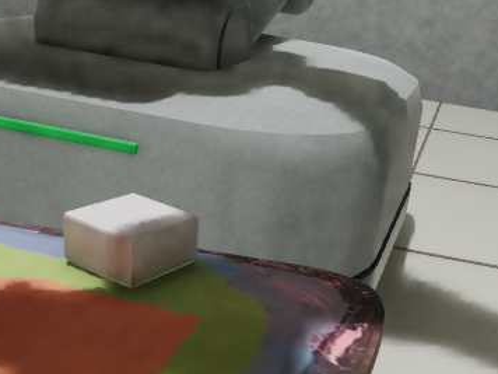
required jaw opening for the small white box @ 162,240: 64 mm
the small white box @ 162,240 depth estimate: 341 mm
